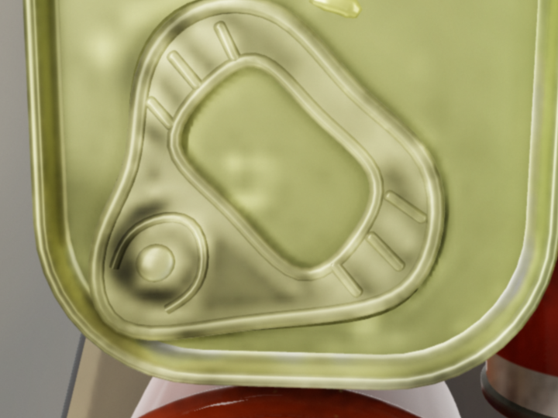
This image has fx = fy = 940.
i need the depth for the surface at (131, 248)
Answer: Around 4 inches.
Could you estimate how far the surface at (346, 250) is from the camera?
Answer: Around 4 inches.
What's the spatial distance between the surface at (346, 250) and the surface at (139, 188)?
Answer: Around 1 inch.
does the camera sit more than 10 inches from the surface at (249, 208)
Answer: Nope.
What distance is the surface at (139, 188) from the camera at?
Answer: Around 4 inches.
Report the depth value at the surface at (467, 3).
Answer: Around 4 inches.
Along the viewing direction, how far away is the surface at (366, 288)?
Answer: Around 4 inches.
